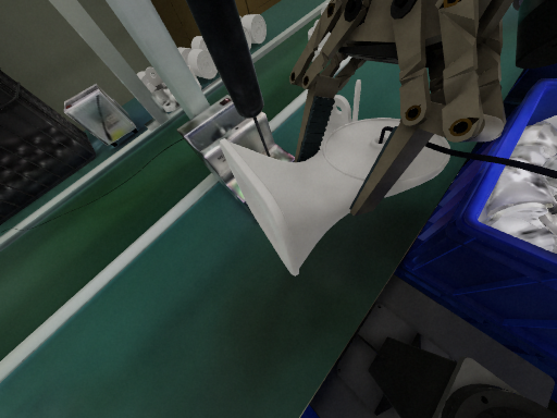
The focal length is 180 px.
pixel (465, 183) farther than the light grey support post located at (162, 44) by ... 29.8 cm.
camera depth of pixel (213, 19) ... 13.5 cm.
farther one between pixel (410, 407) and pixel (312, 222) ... Pixel (410, 407).
